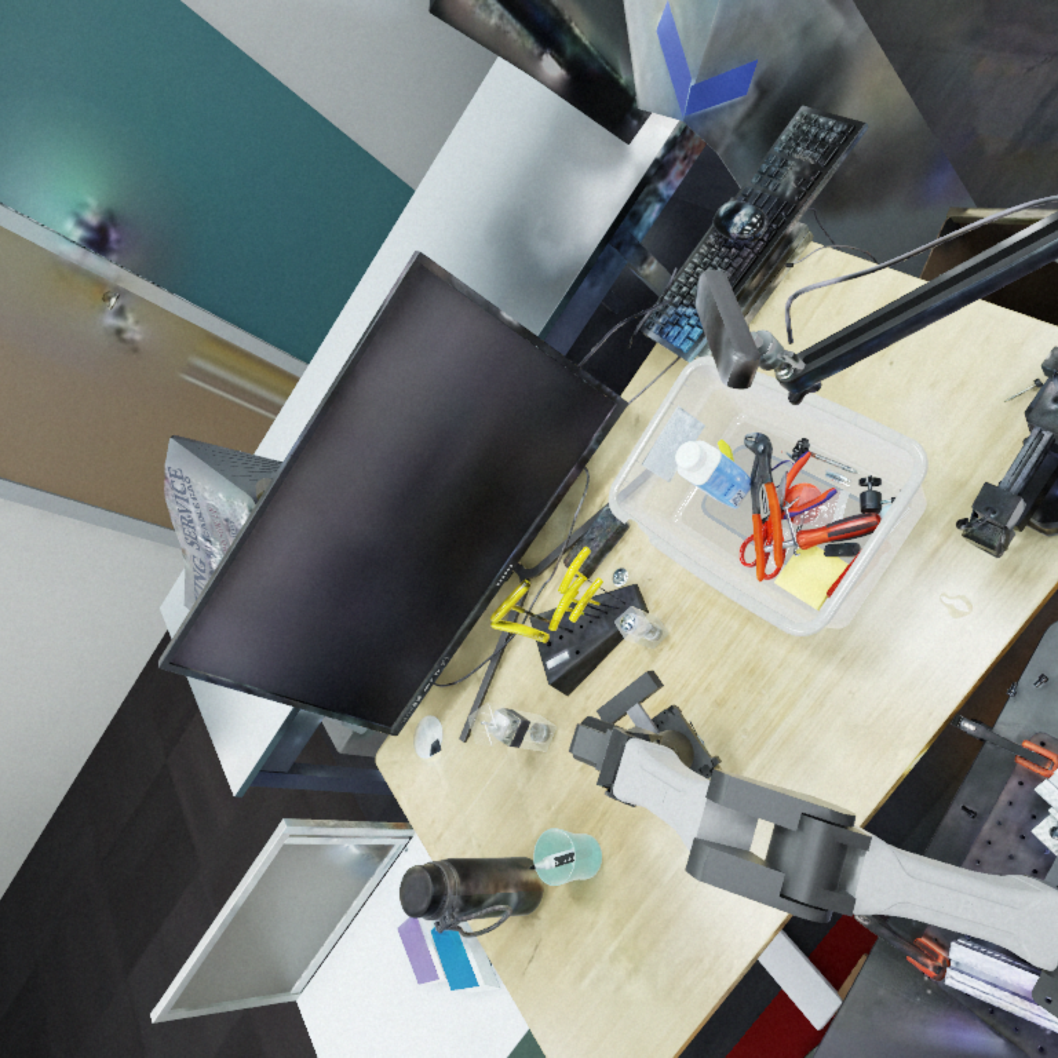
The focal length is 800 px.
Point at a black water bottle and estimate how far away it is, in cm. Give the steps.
Location: (475, 893)
Edges: (482, 858), (484, 933)
Size in the image = √((484 - 482)² + (933 - 858)²) = 75 px
Real size ≈ 10.7 cm
Depth = focal length · real size / size in the image = 800 · 10.7 / 75 = 114.1 cm
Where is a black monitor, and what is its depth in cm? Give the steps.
Location: (374, 591)
Edges: (296, 708), (532, 332)
Size in the image = √((532 - 296)² + (708 - 332)²) = 444 px
Real size ≈ 71.8 cm
Depth = focal length · real size / size in the image = 800 · 71.8 / 444 = 129.4 cm
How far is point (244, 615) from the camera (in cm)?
121.1
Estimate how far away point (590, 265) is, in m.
1.628
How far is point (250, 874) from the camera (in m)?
1.377
